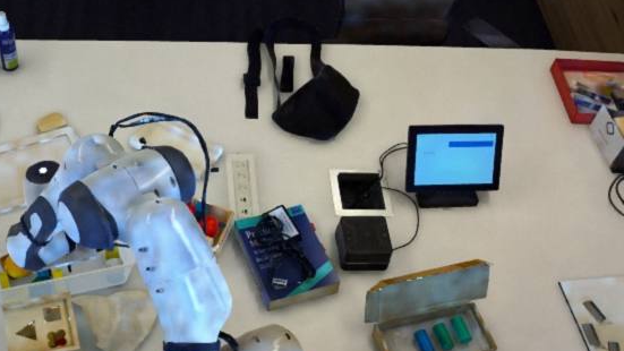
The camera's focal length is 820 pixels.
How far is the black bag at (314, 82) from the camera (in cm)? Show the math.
Actual size ≈ 34.5 cm
Opposite edges: (249, 63), (359, 95)
Size in pixels = √((359 - 249)² + (95 - 63)²) = 115 px
Depth = focal length · actual size / size in pixels = 820 · 34.5 / 115 = 246.0 cm
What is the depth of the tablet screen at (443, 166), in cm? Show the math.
Actual size ≈ 26.0 cm
Opposite edges: (406, 166), (500, 166)
Size in pixels = 500 - 406 = 94 px
Depth = focal length · actual size / size in pixels = 820 · 26.0 / 94 = 226.8 cm
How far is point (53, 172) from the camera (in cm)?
158.0
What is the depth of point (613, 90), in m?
2.52
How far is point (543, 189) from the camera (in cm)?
227.2
